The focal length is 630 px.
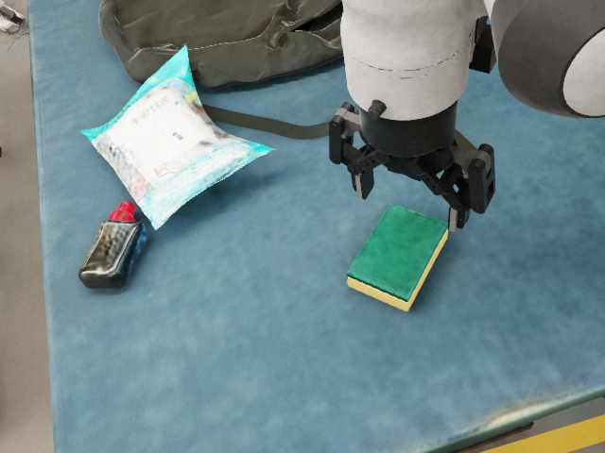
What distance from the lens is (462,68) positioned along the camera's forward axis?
42.5 cm

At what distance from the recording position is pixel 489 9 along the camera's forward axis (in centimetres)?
35.5

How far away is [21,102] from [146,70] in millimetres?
1510

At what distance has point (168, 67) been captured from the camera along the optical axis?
0.818 metres

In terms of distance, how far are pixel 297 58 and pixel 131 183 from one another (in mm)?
273

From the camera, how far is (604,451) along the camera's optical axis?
4.128ft

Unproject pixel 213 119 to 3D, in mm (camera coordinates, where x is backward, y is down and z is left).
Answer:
(-816, -139, 116)

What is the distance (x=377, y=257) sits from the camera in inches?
24.91

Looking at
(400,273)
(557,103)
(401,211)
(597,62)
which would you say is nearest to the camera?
(597,62)

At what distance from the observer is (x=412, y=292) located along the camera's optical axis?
60.7cm

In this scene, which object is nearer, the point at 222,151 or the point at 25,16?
the point at 222,151

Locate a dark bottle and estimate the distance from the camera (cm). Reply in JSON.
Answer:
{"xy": [123, 243], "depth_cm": 67.8}

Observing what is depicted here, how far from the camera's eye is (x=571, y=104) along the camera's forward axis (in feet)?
1.047

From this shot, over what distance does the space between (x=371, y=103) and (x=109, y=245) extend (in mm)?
368

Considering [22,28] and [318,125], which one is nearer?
[318,125]

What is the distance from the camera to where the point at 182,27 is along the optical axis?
0.899 m

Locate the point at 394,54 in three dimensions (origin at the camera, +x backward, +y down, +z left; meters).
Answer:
(-0.396, -0.109, -0.058)

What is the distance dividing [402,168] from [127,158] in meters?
0.361
